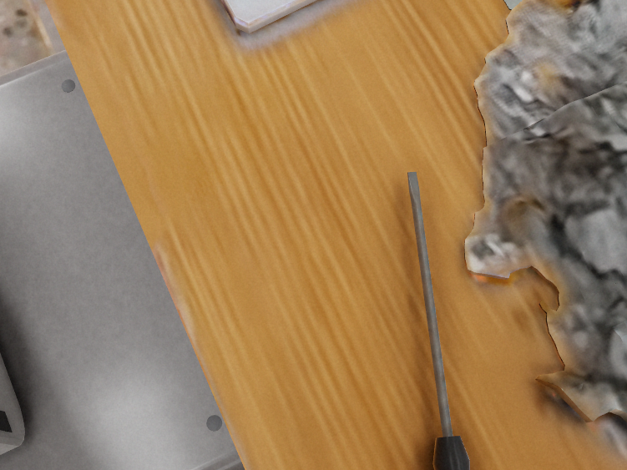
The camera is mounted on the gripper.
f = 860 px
Question: What depth does the camera see the point at x=603, y=136 at?
1: 23.2 centimeters
2: 10.9 centimeters
Answer: 1

Question: Do you think the point at x=503, y=49 or the point at x=212, y=409 is closer to the camera?
1: the point at x=212, y=409
2: the point at x=503, y=49
Answer: 2

Question: Can you tell how far the point at x=598, y=133 is from the camera?
1: 50.9 centimeters
2: 23.3 centimeters
Answer: 2

Question: Can you tell how far the point at x=53, y=235 is from the camera?
1: 68.1 centimeters
2: 32.1 centimeters
Answer: 1

Question: Out of the point at x=538, y=149 and the point at x=29, y=338, which one is the farther away?
1: the point at x=538, y=149
2: the point at x=29, y=338
Answer: 2

Question: How far off is the point at x=53, y=235 from the point at x=503, y=49?
1: 9.1 centimeters
2: 28.8 centimeters
3: 51.2 centimeters
4: 16.2 centimeters
Answer: 3

Question: Could you work out the distance between the point at x=603, y=136 and the point at x=29, y=338?
1: 52.9 centimeters
2: 151.2 centimeters
3: 255.7 centimeters
4: 89.5 centimeters
Answer: 1

